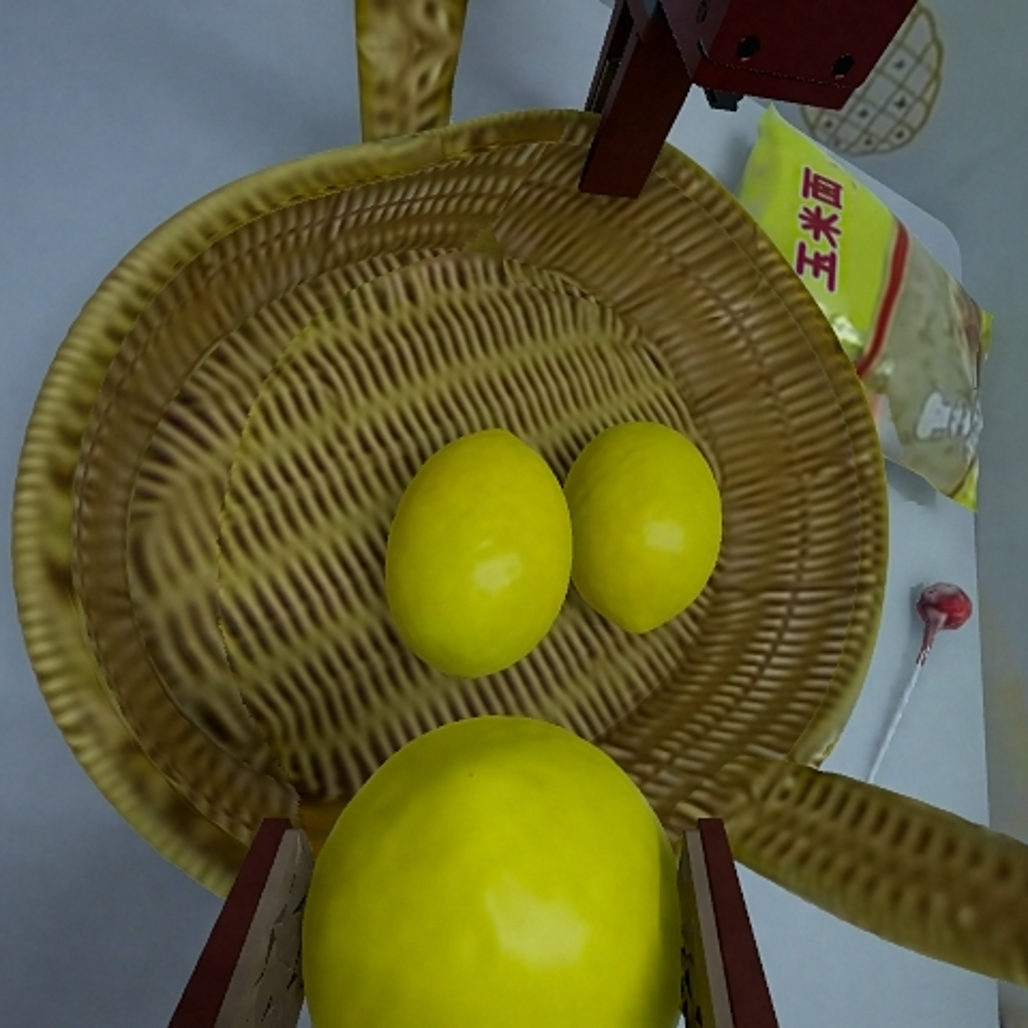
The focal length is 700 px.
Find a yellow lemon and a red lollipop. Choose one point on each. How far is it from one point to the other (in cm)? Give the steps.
Yellow lemon: pixel (467, 497), depth ≈ 20.3 cm
Red lollipop: pixel (945, 602), depth ≈ 36.3 cm
Gap in the image plane ≈ 22.9 cm
Depth gap = 36.3 - 20.3 = 16.0 cm
Total distance = √(gap in the image plane² + depth gap²) = √(22.9² + 16.0²) = 27.9 cm
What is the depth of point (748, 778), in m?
0.211
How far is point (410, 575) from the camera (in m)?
0.202
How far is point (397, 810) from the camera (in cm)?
9.1
